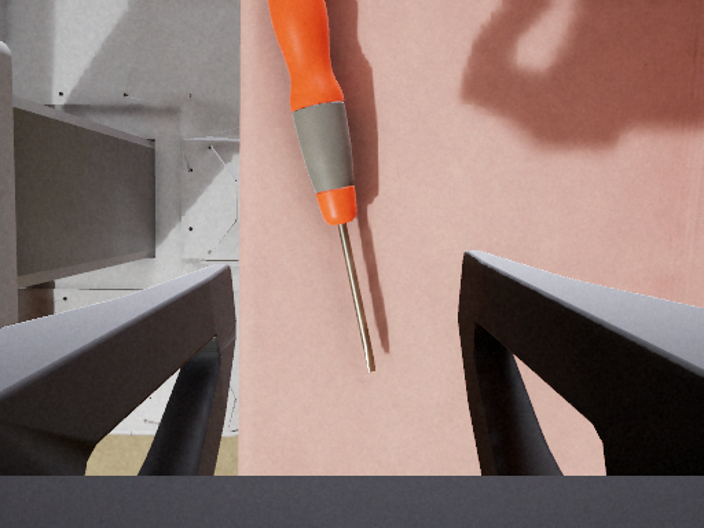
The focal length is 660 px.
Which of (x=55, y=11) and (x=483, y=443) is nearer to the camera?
(x=483, y=443)

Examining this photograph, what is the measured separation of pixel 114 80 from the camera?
672 mm

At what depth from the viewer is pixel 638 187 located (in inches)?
7.38

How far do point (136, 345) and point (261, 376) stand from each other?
0.410ft

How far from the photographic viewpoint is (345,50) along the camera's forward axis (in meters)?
0.18

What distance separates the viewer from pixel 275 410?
193 millimetres

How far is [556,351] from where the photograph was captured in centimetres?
6.7

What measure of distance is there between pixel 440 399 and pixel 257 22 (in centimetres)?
11.9

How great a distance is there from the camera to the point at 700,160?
18.7 cm

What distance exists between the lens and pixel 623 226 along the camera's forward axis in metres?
0.19

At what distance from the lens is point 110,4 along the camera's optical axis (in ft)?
2.18

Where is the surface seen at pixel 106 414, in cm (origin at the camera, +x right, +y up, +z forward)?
(-2.3, -1.4, 6.3)

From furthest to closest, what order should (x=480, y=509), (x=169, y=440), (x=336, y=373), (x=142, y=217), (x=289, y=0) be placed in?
(x=142, y=217), (x=336, y=373), (x=289, y=0), (x=169, y=440), (x=480, y=509)

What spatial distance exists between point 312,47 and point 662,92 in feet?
0.32

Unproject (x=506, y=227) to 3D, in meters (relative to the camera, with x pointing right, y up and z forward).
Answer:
(0.044, 0.010, 0.188)

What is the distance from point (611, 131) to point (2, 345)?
0.17m

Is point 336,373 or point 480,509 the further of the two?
point 336,373
